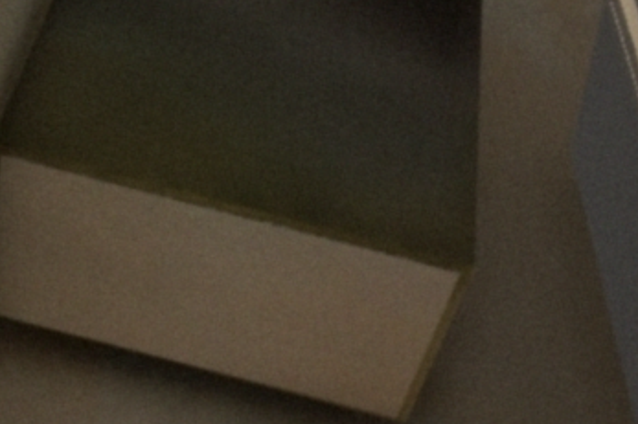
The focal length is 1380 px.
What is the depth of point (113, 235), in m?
0.18
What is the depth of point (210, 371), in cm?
19.7
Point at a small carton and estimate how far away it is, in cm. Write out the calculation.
Position in the image: (206, 123)
Opposite edges: (18, 78), (476, 196)
Apparent size = √((476 − 18)² + (196 − 78)²) = 473 px
Actual size ≈ 6.3 cm
Depth = focal length × actual size ÷ apparent size = 1380 × 6.3 ÷ 473 = 18.4 cm
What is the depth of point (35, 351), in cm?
20.2
